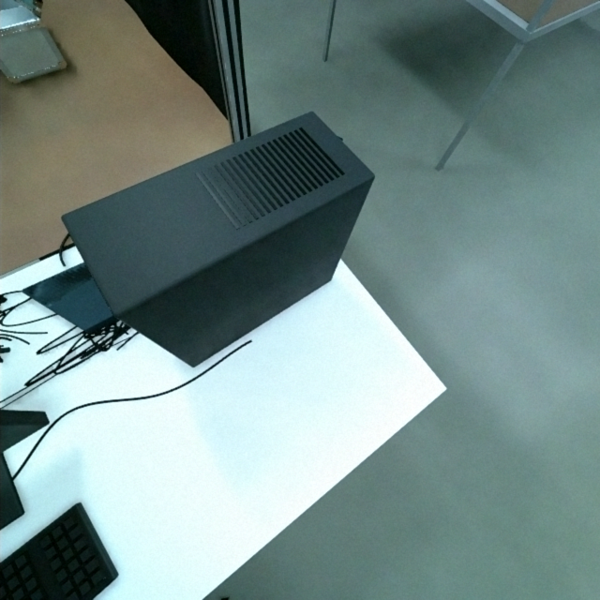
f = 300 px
**Question:** From the camera's point of view, which is nearer: the computer located at (157, 256) or the silver case located at (41, 52)?
**Answer:** The computer.

**Question:** Which is at less depth: pixel (367, 441) or pixel (219, 285)?
**Answer:** Pixel (219, 285).

**Question:** Which is the more distant of pixel (238, 349) and pixel (352, 525)?
**Answer:** Pixel (352, 525).

**Question:** Can you estimate how far the silver case located at (41, 52) is from pixel (352, 525)? Roughly is fine. Write numbers in words.
**Answer:** One hundred eighty-one centimetres.

**Question:** Depth ordering question: pixel (47, 365) in front of pixel (355, 488) relative to the camera? (Y/N)
**Answer:** Y.

**Question:** If I'm looking through this camera, how far away is pixel (130, 371)? Roughly is fine. Write numbers in words.
**Answer:** Sixty-one centimetres.

**Question:** How far apart are the computer located at (157, 256) and pixel (47, 365) in real space, point to point? Roughly is fine. Write numbers in words.
**Answer:** Forty-seven centimetres.

